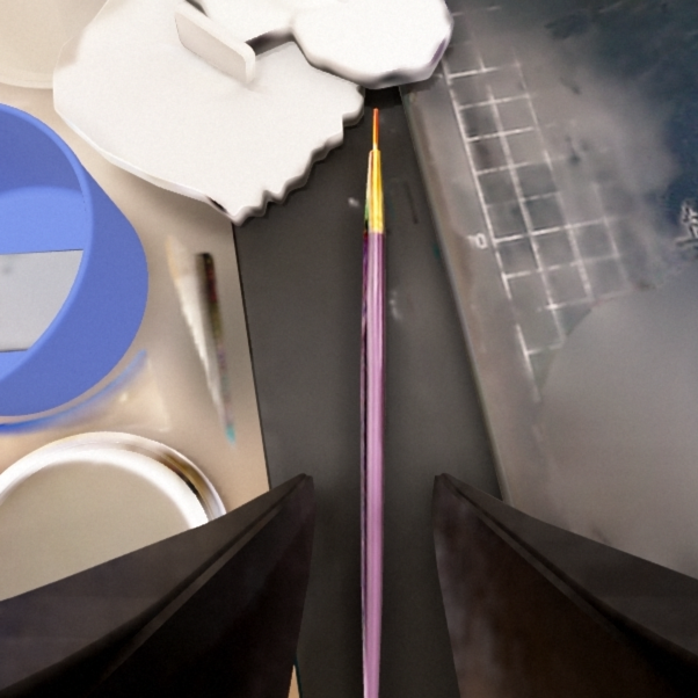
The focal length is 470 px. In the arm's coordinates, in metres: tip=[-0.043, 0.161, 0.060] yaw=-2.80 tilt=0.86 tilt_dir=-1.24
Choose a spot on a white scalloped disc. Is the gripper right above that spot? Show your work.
White scalloped disc: at (269, 128)
Going straight down, the gripper lands at: (372, 487)
Offset right in the picture ≈ -0.028 m
Offset up in the picture ≈ 0.093 m
Picture right, in the arm's axes = (cos(yaw), sin(yaw)) = (cos(-2.80), sin(-2.80)) = (-0.942, -0.335)
Picture up, in the arm's axes = (-sin(yaw), cos(yaw)) = (0.335, -0.942)
Move = offset right × picture right + offset up × picture up = -0.028 × (-0.942, -0.335) + 0.093 × (0.335, -0.942) = (0.058, -0.078) m
Target = tip + move = (-0.043, 0.161) + (0.058, -0.078) = (0.015, 0.083) m
Distance to move = √(0.058² + (-0.078)²) = 0.097 m
Lined up (within 0.02 m)? 0.097 ≥ 0.02, so no
